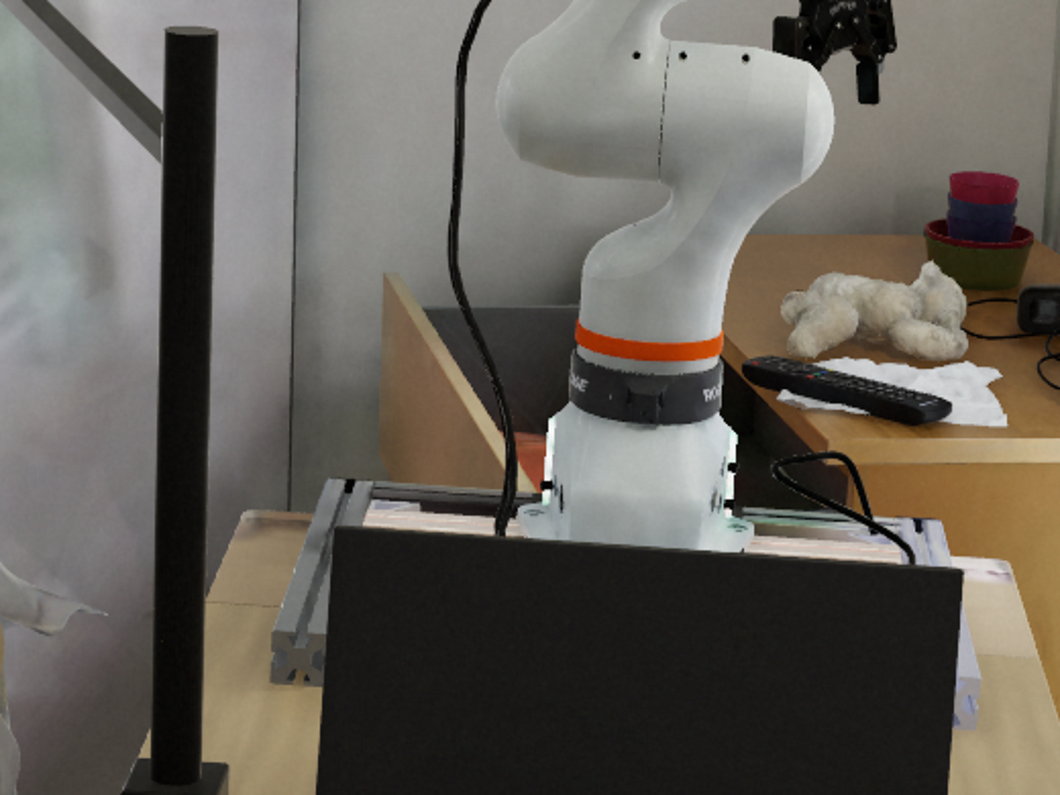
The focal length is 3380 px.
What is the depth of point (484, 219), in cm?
377.8
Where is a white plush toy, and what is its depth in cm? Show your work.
Location: (918, 323)
Opposite edges: (780, 310), (966, 310)
Size in the image = 966 - 780 = 186 px
Real size ~ 18.3 cm
Depth = focal length * real size / size in the image = 3380 * 18.3 / 186 = 332.5 cm
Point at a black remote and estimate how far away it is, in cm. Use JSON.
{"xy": [793, 378], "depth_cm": 311.4}
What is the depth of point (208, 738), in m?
2.275
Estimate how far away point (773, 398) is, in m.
3.163
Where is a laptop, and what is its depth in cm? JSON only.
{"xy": [647, 740], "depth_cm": 192.4}
